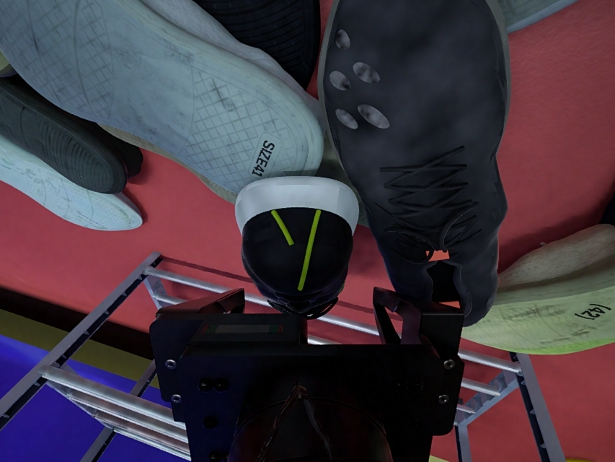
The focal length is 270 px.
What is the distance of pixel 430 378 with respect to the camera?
0.105 meters

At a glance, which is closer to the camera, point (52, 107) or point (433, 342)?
point (433, 342)

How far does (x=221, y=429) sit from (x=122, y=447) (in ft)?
1.941

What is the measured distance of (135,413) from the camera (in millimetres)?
342

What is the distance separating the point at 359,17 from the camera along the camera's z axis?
139 mm

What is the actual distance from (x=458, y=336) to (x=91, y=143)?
37.1 cm

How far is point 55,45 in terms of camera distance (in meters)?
0.167

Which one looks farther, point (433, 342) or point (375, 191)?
point (375, 191)

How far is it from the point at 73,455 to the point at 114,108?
2.121ft

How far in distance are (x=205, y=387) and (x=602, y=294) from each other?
0.273 meters

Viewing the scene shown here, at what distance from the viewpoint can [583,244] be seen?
0.222 m

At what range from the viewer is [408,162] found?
0.165 meters

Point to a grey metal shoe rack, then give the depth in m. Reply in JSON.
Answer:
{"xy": [116, 408], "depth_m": 0.345}

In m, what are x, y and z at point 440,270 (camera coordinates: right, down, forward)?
(0.116, 0.034, 0.237)

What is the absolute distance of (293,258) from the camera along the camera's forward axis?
164 mm

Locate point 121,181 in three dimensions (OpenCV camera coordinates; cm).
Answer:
(-22.0, -5.9, 32.6)

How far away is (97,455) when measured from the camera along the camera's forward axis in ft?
1.411

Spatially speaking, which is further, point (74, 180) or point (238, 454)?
point (74, 180)
